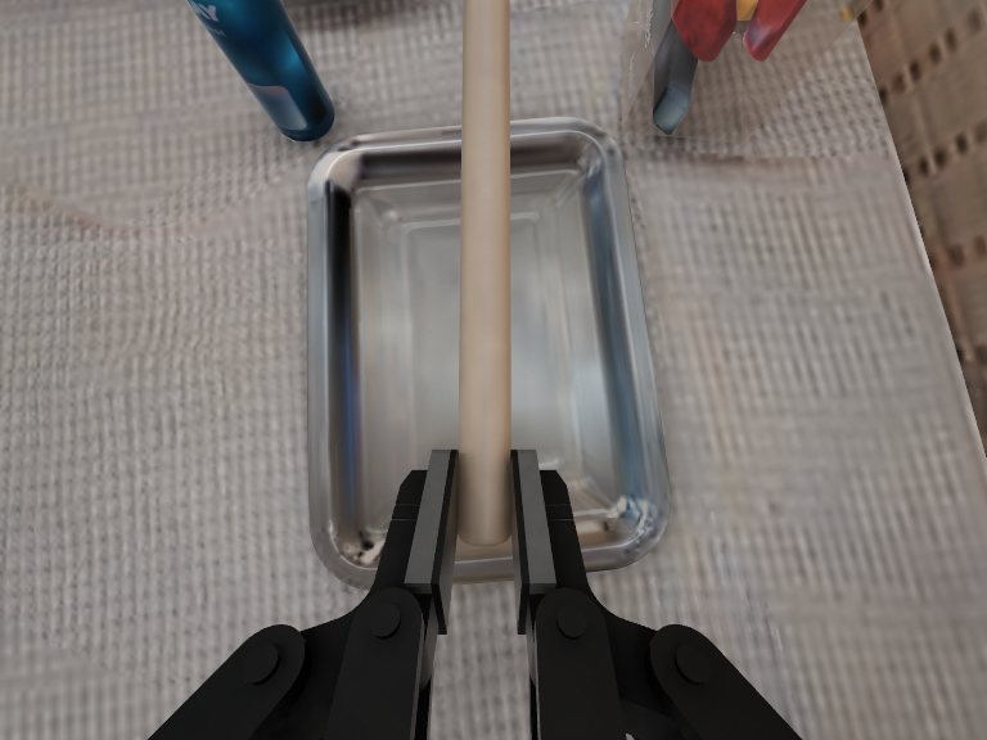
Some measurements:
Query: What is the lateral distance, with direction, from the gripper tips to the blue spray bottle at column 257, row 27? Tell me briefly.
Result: For the blue spray bottle: 108 mm to the left.
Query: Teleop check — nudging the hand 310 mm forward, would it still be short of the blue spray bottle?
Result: no
